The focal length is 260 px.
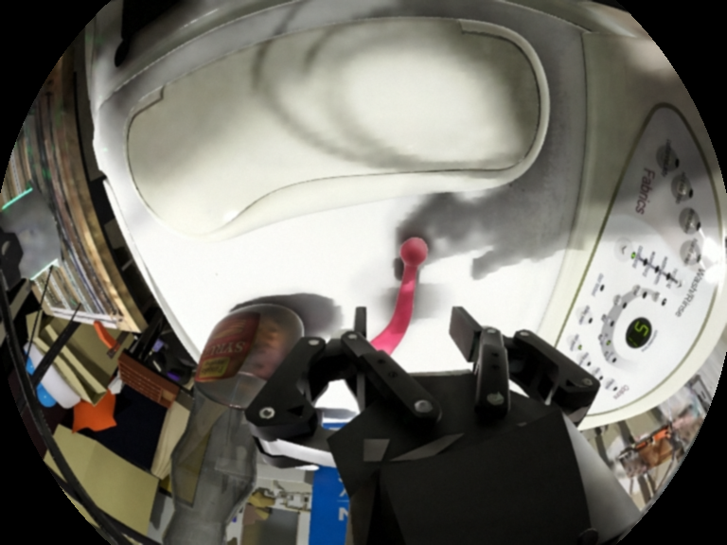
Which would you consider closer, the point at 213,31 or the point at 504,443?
the point at 504,443

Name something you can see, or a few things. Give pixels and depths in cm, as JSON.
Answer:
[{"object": "pink utensil", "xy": [388, 339], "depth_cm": 23.4}, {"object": "rounded lid", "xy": [324, 81], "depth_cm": 11.6}]

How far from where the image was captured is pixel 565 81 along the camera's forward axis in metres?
0.108

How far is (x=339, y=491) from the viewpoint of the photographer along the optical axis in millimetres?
266

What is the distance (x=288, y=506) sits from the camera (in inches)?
45.17

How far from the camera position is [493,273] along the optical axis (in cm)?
20.4

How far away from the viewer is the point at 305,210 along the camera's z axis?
0.559 feet

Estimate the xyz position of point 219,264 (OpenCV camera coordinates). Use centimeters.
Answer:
(-12.5, -0.7, 19.8)

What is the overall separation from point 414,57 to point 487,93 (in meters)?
0.049

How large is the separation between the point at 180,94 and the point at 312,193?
12.3 cm

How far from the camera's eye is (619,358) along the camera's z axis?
0.145 meters

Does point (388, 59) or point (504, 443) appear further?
point (388, 59)

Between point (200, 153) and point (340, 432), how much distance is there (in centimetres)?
17.6

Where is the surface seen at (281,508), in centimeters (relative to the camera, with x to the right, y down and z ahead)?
(-54.8, 158.1, 113.4)

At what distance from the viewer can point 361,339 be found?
0.118m

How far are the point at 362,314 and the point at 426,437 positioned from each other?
0.306 ft

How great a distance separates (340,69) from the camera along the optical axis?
0.112 metres

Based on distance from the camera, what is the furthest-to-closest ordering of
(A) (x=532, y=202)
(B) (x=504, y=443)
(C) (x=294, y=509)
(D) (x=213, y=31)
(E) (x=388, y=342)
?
(C) (x=294, y=509) > (E) (x=388, y=342) > (A) (x=532, y=202) > (D) (x=213, y=31) > (B) (x=504, y=443)
